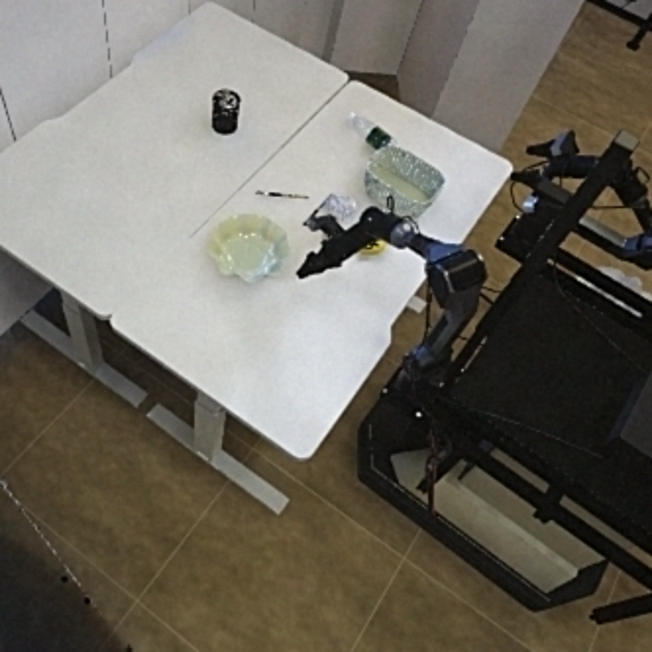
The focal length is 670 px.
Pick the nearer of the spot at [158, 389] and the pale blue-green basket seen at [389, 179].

the pale blue-green basket seen at [389, 179]

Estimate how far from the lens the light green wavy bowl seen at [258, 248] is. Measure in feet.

5.9 feet

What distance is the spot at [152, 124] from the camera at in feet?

6.4 feet

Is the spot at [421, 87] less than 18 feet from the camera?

yep

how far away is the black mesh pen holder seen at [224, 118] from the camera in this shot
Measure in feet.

6.6 feet

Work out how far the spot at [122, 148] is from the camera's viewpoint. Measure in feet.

6.2 feet

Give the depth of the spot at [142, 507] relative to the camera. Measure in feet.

6.9 feet

